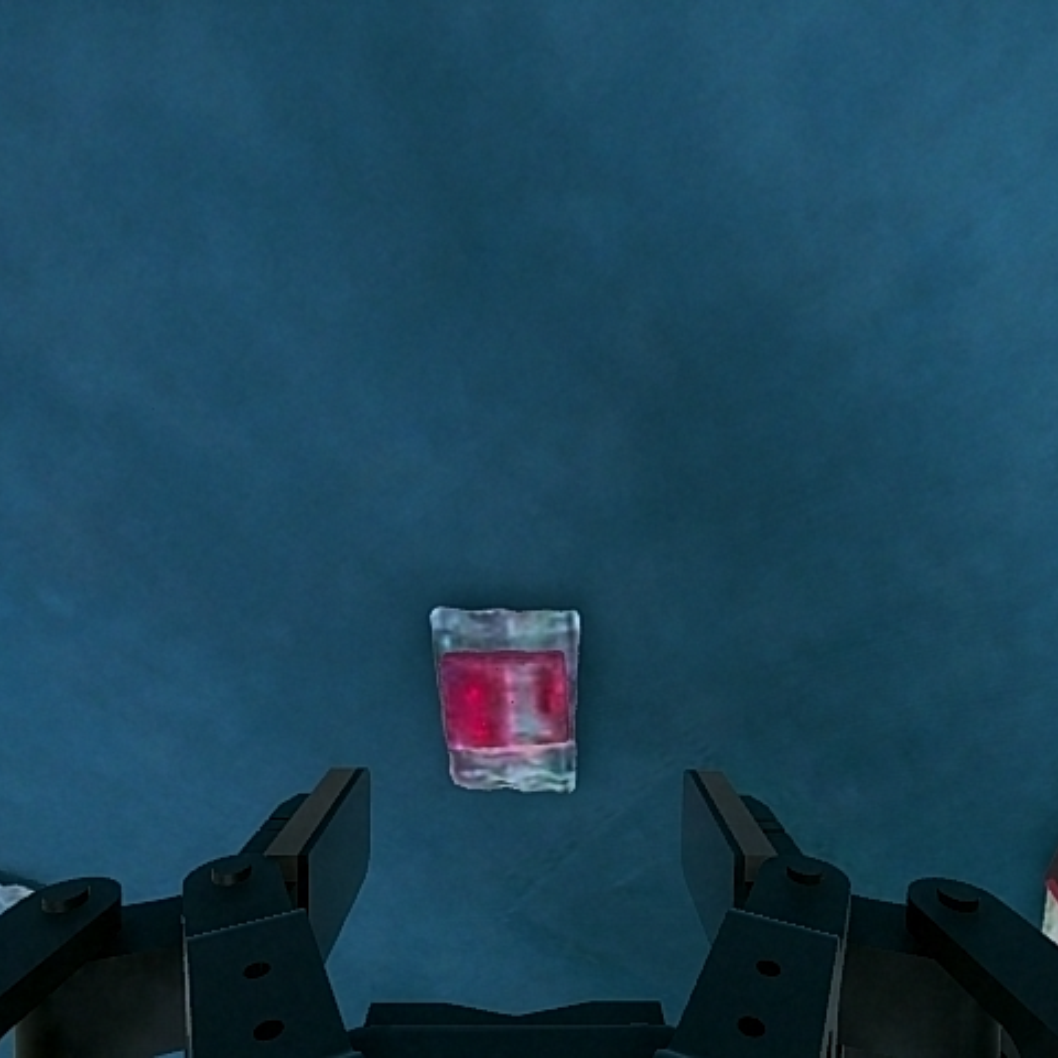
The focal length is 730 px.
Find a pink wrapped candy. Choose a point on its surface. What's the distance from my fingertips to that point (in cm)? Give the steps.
Where the fingertips would meet: at (526, 818), depth ≈ 14.3 cm
Pink wrapped candy: at (514, 708), depth ≈ 21.2 cm
Forward = object depth - fingertip depth = 21.2 - 14.3 = 6.9 cm
Right of the fingertips ≈ -0.7 cm
Down from the fingertips ≈ -0.5 cm
Total distance = √(forward² + right² + down²) = √(6.9² + (-0.7)² + (-0.5)²) = 7.0 cm
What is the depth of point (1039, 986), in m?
0.079
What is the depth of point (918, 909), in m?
0.094
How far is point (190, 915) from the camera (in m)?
0.089
